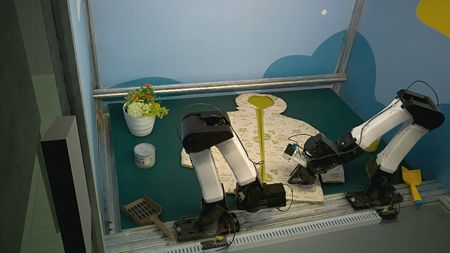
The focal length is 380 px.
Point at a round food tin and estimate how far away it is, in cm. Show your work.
Pixel: (146, 152)
Edges: (144, 143), (144, 169)
Apparent span = 169 - 143 = 26 px
Physical span ≈ 9.7 cm
Depth = focal length · physical span / apparent span = 380 · 9.7 / 26 = 141.8 cm
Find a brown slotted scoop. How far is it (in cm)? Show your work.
Pixel: (149, 220)
Edges: (144, 225), (159, 205)
Apparent span = √((159 - 144)² + (225 - 205)²) = 25 px
Physical span ≈ 7.9 cm
Depth = focal length · physical span / apparent span = 380 · 7.9 / 25 = 120.1 cm
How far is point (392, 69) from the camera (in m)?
1.66
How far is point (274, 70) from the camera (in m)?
1.89
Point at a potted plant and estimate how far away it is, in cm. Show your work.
Pixel: (144, 114)
Edges: (132, 91), (153, 126)
Apparent span = √((153 - 132)² + (126 - 91)²) = 41 px
Physical span ≈ 16.7 cm
Depth = focal length · physical span / apparent span = 380 · 16.7 / 41 = 154.8 cm
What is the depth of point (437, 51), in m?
1.42
